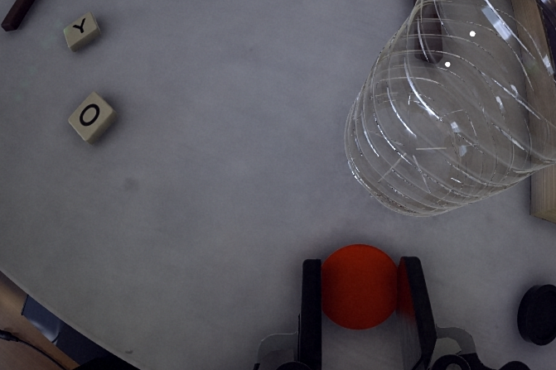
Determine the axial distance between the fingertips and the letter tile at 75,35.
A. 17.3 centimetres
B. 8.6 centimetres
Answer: B
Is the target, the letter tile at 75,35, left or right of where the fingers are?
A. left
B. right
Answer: A
